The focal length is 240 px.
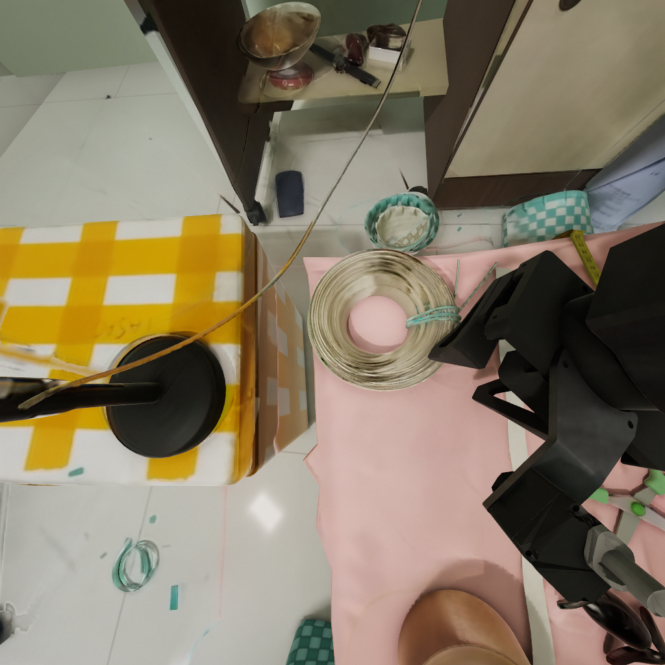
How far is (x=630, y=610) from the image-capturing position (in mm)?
174

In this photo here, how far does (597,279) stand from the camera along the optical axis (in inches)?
10.22

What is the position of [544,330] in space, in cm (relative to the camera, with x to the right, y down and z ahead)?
(10.1, -0.1, 11.2)

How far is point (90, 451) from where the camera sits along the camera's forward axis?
224 mm

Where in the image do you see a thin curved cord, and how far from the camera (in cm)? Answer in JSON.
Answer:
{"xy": [87, 379], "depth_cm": 13.5}

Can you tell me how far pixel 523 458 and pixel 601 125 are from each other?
0.576m

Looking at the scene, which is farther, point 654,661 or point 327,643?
point 327,643

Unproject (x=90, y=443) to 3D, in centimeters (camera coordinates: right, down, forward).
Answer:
(-23.1, 10.6, 22.6)

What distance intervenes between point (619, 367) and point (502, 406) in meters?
0.094

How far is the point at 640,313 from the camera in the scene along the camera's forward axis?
3.05 inches

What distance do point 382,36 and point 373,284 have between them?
0.666 meters

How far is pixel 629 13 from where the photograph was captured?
28.7 centimetres

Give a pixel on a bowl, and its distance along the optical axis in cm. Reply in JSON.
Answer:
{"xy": [297, 30], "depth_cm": 51.4}

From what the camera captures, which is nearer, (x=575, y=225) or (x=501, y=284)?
(x=501, y=284)

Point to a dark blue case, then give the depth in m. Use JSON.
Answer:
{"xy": [291, 205], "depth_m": 0.695}

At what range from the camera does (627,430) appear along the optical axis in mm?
104

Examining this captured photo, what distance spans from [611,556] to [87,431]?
358 millimetres

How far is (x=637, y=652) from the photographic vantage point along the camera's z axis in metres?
0.169

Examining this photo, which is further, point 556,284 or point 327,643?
point 327,643

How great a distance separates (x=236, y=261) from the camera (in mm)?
258
